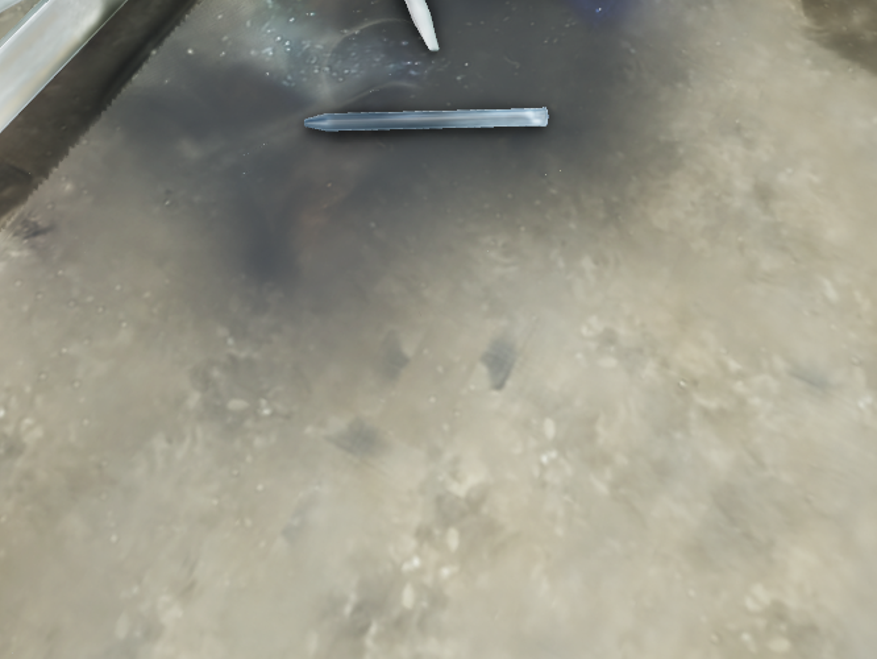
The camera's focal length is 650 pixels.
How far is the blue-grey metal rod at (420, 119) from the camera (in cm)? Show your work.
True span ~ 21.5 cm
Opposite edges: (304, 122), (547, 117)
Span in pixels = sqrt((547 - 304)**2 + (122 - 117)**2) = 243 px
Depth = focal length * true span / span in pixels = 650 * 21.5 / 243 = 57.5 cm
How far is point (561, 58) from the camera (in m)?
0.623
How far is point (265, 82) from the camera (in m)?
0.602
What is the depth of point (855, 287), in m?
0.550
